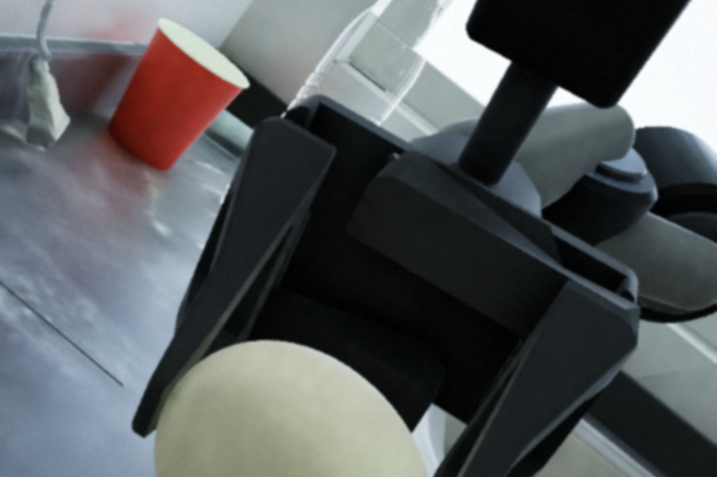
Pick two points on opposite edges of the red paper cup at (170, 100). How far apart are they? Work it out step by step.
True size: about 6.2 cm
Opposite edges: (134, 73), (207, 127)
Size in the image = sqrt((207 - 134)^2 + (127 - 73)^2) = 91 px
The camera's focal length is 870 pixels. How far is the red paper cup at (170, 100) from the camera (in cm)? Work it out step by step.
Distance from the camera = focal length * true size / size in the image = 870 * 6.2 / 91 = 59.3 cm
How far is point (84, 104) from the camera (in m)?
0.610
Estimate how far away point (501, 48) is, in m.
0.214
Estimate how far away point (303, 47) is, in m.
0.857
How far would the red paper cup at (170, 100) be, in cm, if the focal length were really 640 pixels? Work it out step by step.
Distance from the camera = focal length * true size / size in the image = 640 * 6.2 / 91 = 43.6 cm
